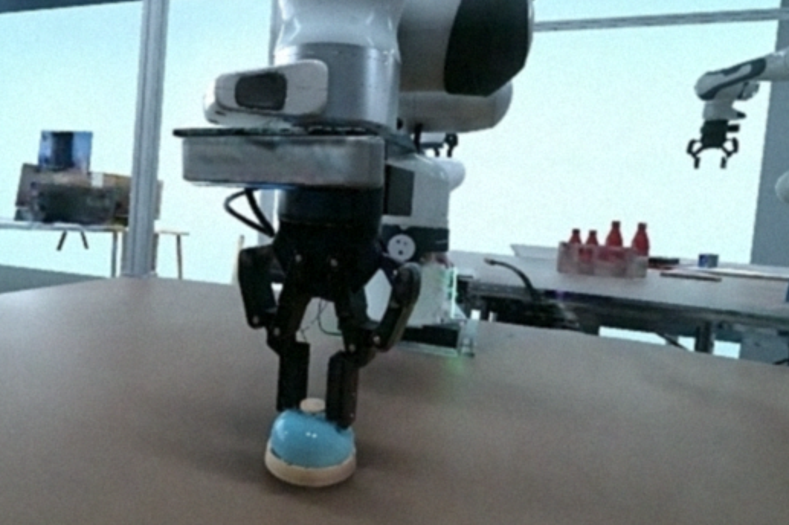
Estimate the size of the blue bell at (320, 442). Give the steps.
True size: about 6.2 cm
Opposite edges: (267, 442), (354, 442)
Size in pixels = 354 - 267 = 87 px
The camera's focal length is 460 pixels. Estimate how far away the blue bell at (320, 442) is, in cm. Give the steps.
Depth = focal length * true size / size in pixels = 460 * 6.2 / 87 = 32.8 cm
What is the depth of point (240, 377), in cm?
48.6
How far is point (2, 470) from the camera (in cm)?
29.9
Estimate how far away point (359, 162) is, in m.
0.22
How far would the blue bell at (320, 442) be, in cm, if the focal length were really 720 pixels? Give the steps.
Depth = focal length * true size / size in pixels = 720 * 6.2 / 87 = 51.3 cm
